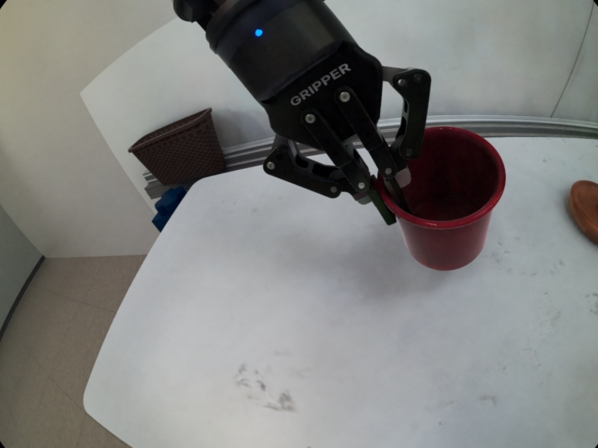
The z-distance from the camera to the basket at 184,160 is 740 mm.
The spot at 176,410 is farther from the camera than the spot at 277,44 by 118 mm.
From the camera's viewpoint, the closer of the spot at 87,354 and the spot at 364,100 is the spot at 364,100.
